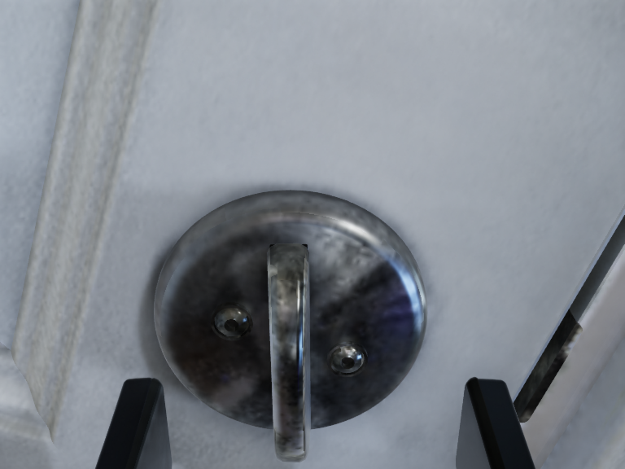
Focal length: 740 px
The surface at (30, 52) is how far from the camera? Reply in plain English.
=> From where the picture was taken, the surface at (30, 52) is about 15.3 cm away.
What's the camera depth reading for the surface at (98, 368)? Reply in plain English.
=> From where the picture was taken, the surface at (98, 368) is about 18.0 cm away.
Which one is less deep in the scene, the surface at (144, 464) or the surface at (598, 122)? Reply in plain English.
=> Between the surface at (144, 464) and the surface at (598, 122), the one closer to the camera is the surface at (144, 464).
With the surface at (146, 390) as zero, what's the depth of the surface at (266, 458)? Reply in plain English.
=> In this image, the surface at (266, 458) is behind the surface at (146, 390) by roughly 6.3 cm.
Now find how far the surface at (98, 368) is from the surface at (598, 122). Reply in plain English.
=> As the crow flies, the surface at (598, 122) to the surface at (98, 368) is 12.7 cm.
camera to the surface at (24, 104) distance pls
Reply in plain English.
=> The camera depth at the surface at (24, 104) is 15.8 cm.
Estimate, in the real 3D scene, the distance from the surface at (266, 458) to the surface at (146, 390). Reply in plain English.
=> The actual distance between the surface at (266, 458) and the surface at (146, 390) is close to 7.2 cm.
